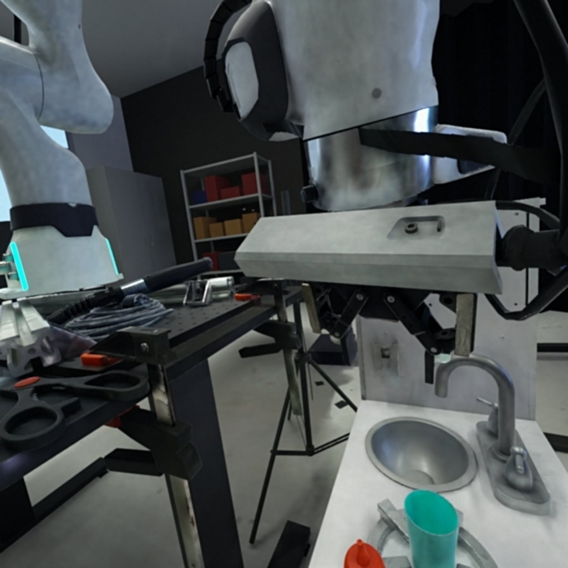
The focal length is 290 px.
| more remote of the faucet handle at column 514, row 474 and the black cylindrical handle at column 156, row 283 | black cylindrical handle |
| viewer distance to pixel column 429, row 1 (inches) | 5.6 |
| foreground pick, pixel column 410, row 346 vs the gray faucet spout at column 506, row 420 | gray faucet spout at column 506, row 420 |
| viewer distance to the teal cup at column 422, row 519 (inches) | 12.2 |
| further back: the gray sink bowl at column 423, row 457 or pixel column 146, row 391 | gray sink bowl at column 423, row 457 |
